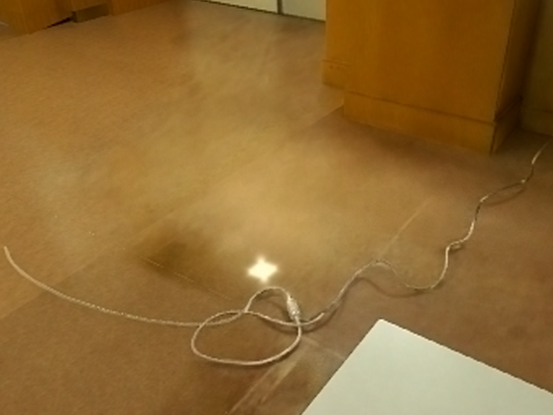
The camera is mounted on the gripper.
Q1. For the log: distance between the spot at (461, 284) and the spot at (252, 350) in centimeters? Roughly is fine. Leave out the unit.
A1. 67

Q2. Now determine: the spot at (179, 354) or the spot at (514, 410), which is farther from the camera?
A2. spot at (179, 354)

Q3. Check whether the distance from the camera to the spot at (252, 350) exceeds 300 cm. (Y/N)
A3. N

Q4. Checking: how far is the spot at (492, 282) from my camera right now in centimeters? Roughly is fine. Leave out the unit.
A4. 171

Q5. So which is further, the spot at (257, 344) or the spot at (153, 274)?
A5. spot at (153, 274)

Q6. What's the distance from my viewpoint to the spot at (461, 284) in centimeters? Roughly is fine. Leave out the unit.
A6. 171

